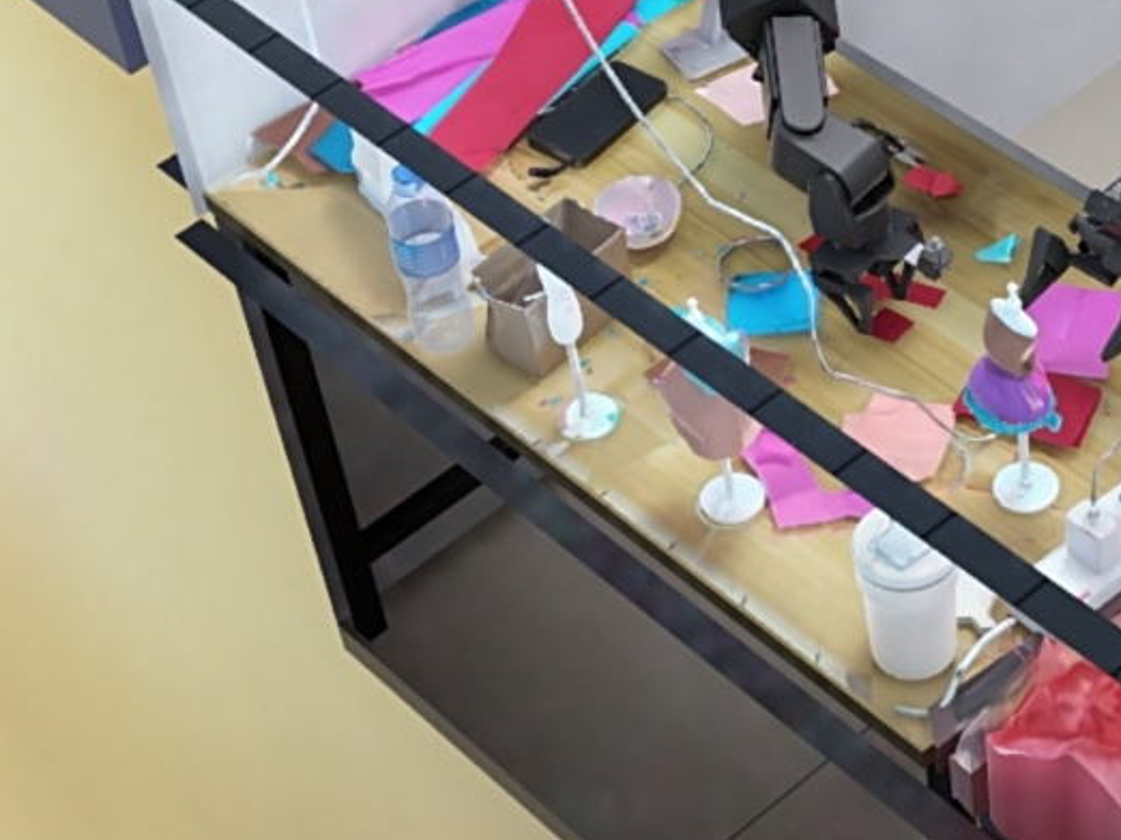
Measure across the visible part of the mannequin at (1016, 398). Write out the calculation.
Physical span ≈ 7.8 cm
Endpoints: (970, 411), (1051, 390)
Apparent span = √((1051 − 970)² + (411 − 390)²) = 84 px
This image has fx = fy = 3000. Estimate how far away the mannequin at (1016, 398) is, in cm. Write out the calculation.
Distance from the camera = focal length × physical span / apparent span = 3000 × 7.8 / 84 = 278.6 cm
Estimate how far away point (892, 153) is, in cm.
319.0
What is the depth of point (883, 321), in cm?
302.4
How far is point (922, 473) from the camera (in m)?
2.874
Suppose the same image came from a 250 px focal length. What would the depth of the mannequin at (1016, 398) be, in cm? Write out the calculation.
Distance from the camera = focal length × physical span / apparent span = 250 × 7.8 / 84 = 23.2 cm
